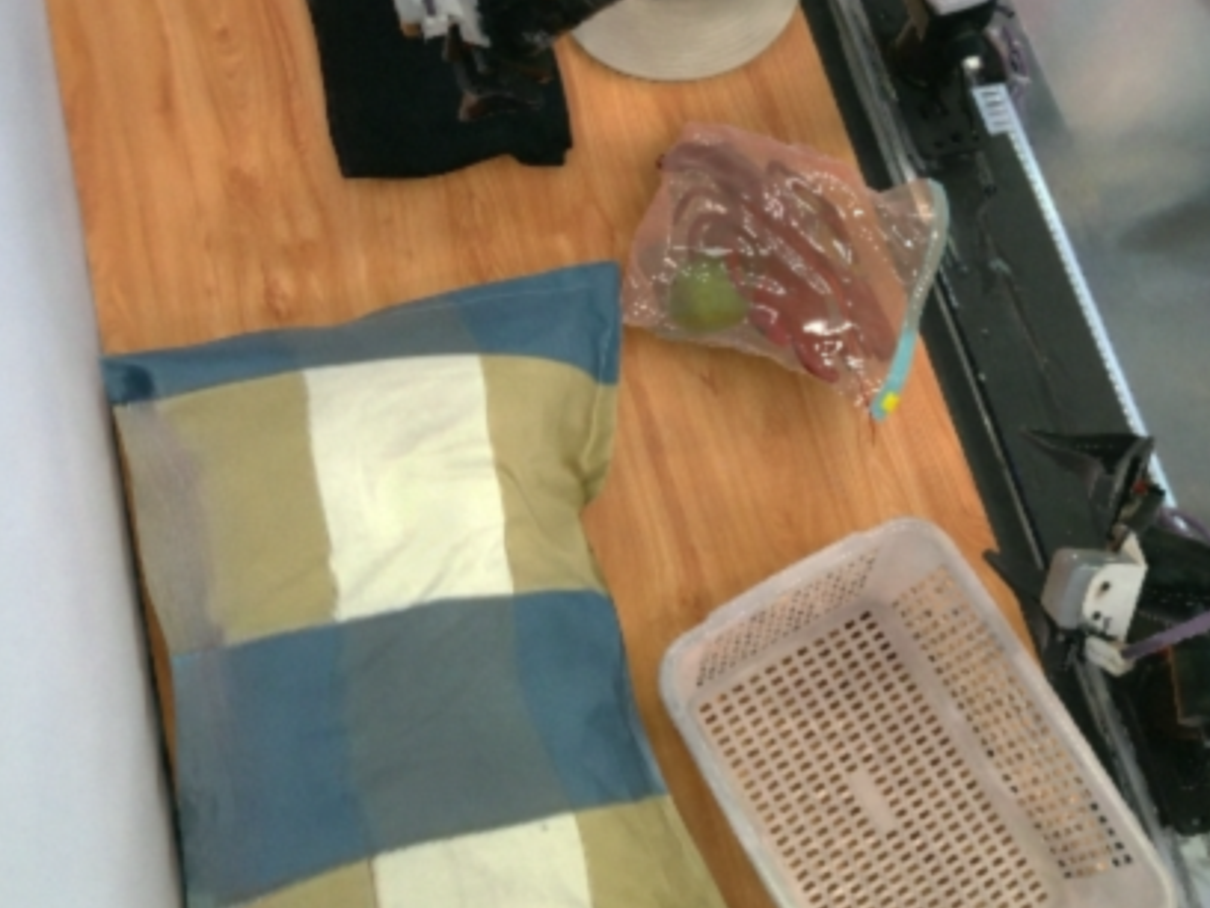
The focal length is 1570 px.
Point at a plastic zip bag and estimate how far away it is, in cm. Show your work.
Pixel: (731, 224)
Endpoints: (640, 224), (925, 305)
Span in the image = √((925 - 640)² + (305 - 224)²) = 296 px
True span ≈ 24.7 cm
Depth = focal length × true span / span in the image = 1570 × 24.7 / 296 = 131.0 cm
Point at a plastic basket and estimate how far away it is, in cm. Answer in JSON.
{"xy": [1107, 903], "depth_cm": 117.1}
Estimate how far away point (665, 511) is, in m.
1.312
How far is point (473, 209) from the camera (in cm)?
140.3
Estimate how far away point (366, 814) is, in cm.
104.1
